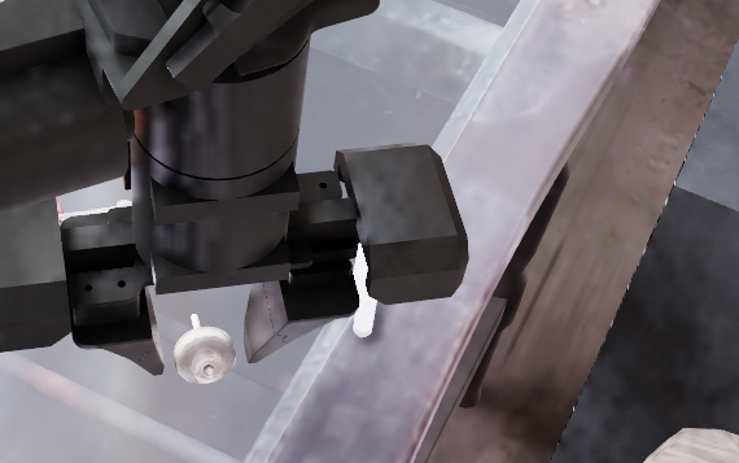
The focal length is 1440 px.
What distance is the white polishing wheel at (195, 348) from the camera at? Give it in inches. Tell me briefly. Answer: 23.3 inches from the camera.
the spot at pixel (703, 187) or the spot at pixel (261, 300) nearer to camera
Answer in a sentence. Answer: The spot at pixel (261, 300) is nearer.
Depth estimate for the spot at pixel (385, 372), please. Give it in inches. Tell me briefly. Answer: Roughly 24.4 inches from the viewpoint.
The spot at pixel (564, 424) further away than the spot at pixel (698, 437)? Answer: yes
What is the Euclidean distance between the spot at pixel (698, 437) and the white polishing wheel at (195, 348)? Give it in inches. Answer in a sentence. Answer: The distance is about 10.8 inches.
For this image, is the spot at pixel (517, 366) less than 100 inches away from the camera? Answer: yes
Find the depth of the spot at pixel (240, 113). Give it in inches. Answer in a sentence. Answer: It's about 17.2 inches away.
